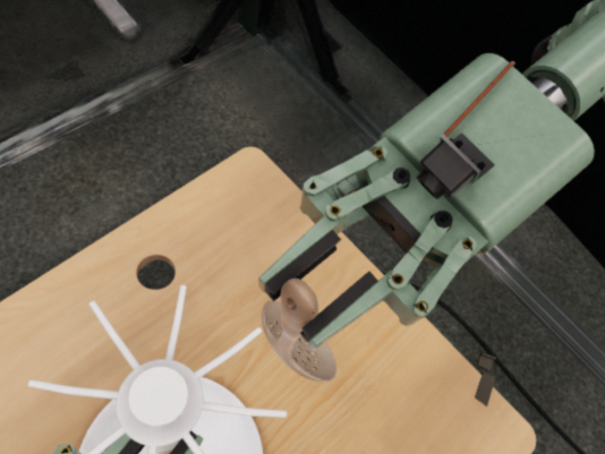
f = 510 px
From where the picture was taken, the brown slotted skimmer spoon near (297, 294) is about 0.25 metres away.
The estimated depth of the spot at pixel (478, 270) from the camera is 1.52 metres.
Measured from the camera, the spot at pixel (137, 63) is 1.62 metres away.
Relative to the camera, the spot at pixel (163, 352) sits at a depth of 0.64 metres.
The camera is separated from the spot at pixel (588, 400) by 1.39 metres.
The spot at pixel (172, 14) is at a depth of 1.74 metres.
